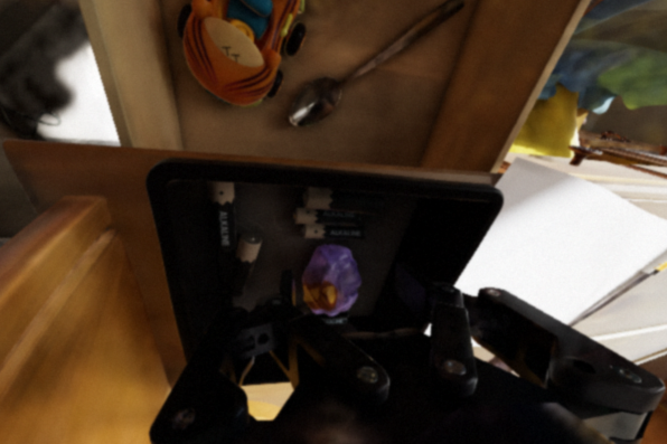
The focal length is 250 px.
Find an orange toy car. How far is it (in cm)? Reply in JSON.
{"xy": [249, 60], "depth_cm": 20.7}
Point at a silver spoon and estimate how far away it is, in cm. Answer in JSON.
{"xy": [316, 101], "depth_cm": 28.6}
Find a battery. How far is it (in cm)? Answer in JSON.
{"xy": [221, 215], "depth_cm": 14.7}
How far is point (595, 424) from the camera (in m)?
0.071
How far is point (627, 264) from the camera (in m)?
0.278
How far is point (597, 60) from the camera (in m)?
0.394
